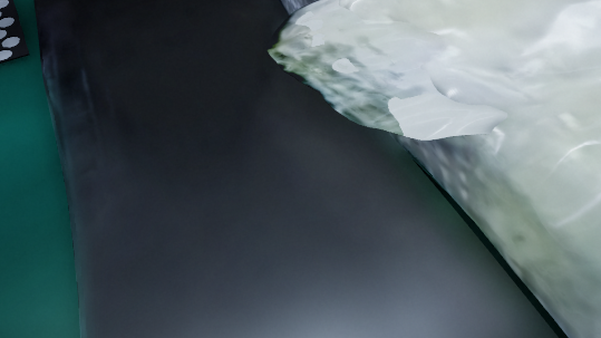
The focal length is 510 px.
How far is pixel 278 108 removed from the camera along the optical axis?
0.248 m

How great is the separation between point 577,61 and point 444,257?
0.098 meters

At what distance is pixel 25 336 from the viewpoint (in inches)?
7.55

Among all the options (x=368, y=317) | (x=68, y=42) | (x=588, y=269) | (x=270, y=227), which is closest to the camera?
(x=588, y=269)

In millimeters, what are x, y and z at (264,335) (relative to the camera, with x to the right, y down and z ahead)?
(-13, 61, 187)

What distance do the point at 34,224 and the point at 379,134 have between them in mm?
159

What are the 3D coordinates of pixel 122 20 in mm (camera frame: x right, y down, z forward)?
(-99, -82, 278)

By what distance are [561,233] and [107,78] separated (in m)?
0.212

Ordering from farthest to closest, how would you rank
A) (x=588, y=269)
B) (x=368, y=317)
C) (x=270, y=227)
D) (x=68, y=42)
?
(x=68, y=42), (x=270, y=227), (x=368, y=317), (x=588, y=269)

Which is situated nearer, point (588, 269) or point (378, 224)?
point (588, 269)

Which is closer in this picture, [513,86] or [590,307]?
[590,307]

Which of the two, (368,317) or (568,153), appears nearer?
(568,153)

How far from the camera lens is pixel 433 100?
0.192m

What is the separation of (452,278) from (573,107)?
7.7cm

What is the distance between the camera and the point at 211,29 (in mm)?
278

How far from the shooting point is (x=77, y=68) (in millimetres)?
257

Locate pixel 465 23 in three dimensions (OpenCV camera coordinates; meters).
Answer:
(0.072, -0.063, 0.219)

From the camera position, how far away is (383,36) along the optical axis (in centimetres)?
21.4

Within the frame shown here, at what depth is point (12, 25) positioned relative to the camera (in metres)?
0.292

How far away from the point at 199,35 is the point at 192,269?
0.135 metres

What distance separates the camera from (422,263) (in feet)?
0.667

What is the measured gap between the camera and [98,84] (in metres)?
0.250

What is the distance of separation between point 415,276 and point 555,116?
7.8 centimetres
